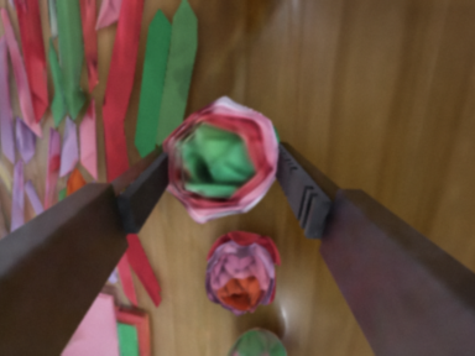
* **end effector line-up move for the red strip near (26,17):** 15cm to the left and 7cm up
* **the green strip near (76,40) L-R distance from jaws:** 11cm to the left
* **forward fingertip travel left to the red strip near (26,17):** 8cm
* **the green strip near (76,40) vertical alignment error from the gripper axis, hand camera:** 6cm up
